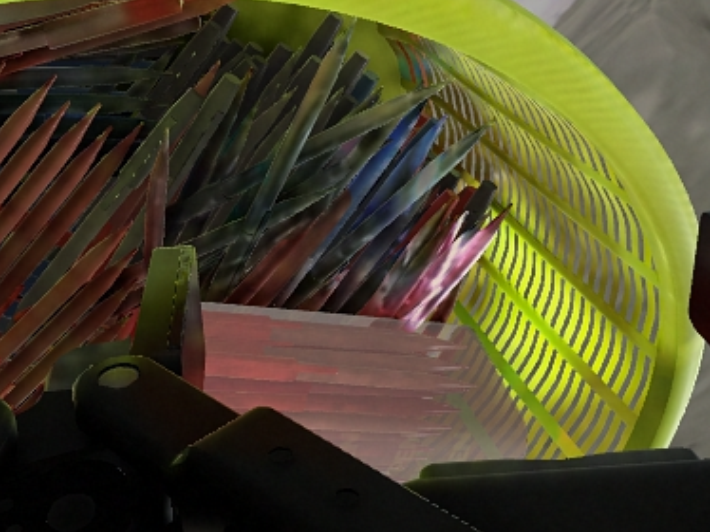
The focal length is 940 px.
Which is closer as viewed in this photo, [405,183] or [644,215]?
[644,215]

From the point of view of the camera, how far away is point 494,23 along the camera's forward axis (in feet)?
0.722

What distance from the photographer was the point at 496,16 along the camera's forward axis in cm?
22.0

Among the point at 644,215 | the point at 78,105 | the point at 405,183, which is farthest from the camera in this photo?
the point at 405,183

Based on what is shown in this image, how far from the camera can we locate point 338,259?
38.6cm

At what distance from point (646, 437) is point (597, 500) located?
29.1cm

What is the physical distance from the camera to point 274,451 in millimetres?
94

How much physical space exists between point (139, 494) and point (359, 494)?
39mm

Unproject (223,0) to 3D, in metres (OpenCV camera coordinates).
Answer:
(-0.047, -0.095, 0.331)

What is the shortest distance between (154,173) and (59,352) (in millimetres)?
89

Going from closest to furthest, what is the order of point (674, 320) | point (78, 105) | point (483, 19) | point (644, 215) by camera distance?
point (483, 19) < point (644, 215) < point (674, 320) < point (78, 105)

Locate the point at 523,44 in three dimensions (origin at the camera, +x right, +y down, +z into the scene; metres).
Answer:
(0.040, -0.052, 0.226)

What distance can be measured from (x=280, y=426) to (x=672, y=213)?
0.699 ft

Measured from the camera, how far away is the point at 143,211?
36.7 cm

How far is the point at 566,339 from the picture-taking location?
402mm

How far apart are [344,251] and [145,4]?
0.128 meters

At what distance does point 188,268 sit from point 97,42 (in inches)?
8.16

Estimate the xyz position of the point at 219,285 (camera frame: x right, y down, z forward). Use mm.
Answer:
(-55, 8, 379)

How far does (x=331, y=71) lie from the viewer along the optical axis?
0.315 meters

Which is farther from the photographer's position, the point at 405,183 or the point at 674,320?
the point at 405,183

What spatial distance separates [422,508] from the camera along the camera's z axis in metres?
0.087

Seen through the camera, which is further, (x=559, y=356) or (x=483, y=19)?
(x=559, y=356)

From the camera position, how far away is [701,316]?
0.166 metres
